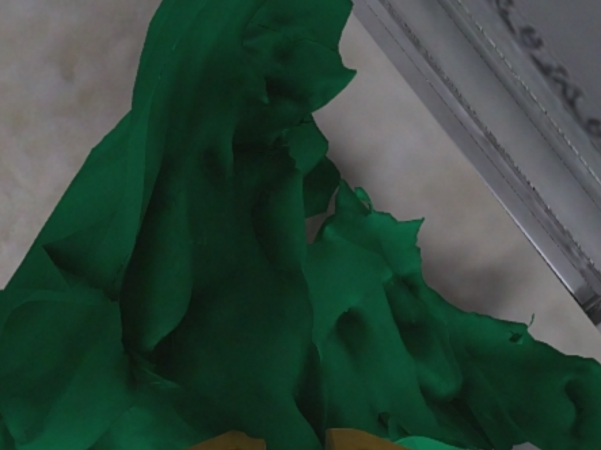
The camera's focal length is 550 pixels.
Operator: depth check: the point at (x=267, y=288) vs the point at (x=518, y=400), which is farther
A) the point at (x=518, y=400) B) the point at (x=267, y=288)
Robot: A)
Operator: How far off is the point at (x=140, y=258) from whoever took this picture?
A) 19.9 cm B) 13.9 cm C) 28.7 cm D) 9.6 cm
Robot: D)
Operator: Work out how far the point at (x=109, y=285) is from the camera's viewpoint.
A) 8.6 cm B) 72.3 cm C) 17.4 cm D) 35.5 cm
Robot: A)
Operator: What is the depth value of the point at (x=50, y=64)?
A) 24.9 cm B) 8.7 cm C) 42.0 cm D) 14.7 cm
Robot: A)
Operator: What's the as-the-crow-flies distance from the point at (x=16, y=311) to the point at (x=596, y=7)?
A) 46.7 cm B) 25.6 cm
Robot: B)
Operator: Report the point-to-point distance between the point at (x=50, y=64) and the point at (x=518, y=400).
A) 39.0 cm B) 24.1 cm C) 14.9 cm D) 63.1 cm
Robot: B)
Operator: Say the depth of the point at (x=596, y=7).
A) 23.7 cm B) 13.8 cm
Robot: A)
